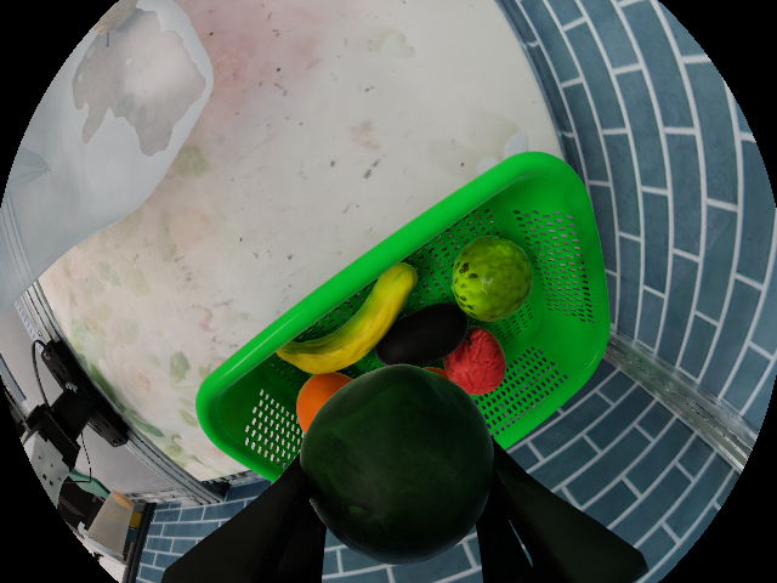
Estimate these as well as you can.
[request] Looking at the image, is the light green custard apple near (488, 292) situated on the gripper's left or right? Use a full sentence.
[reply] The side of the gripper that the light green custard apple near (488, 292) is on is the right.
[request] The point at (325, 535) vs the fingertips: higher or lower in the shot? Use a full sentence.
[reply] The point at (325, 535) is lower in the shot.
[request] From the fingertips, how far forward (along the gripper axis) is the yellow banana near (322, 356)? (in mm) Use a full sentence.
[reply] In the pointing direction, the distance still to close between the jaws and the yellow banana is 132 mm.
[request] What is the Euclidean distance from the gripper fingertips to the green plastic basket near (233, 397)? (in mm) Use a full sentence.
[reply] The distance from the fingertips to the green plastic basket is 186 mm.
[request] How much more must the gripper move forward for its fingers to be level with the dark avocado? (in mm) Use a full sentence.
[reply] Looking down the gripper's axis, the fingertips are behind the dark avocado by 135 mm.
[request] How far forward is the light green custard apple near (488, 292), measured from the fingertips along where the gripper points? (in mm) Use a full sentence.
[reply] For the fingertips to be even with the light green custard apple near (488, 292), the arm must advance 129 mm.
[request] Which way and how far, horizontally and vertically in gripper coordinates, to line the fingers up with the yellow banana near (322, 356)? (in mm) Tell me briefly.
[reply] Go 64 mm left and 58 mm down.
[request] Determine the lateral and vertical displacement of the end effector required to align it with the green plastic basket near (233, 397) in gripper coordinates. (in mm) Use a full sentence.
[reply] It's 143 mm left and 80 mm down in the gripper's frame.
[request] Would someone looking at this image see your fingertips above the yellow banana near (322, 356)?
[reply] No.
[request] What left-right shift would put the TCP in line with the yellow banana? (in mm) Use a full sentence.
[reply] The horizontal offset in the image from the tool tip to the yellow banana is 64 mm left.
